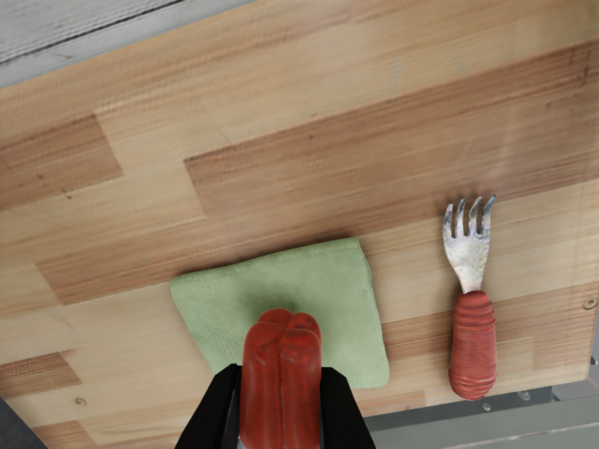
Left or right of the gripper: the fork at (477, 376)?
right
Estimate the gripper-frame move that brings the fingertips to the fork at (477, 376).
right: 10.8 cm, down: 1.7 cm and forward: 1.7 cm
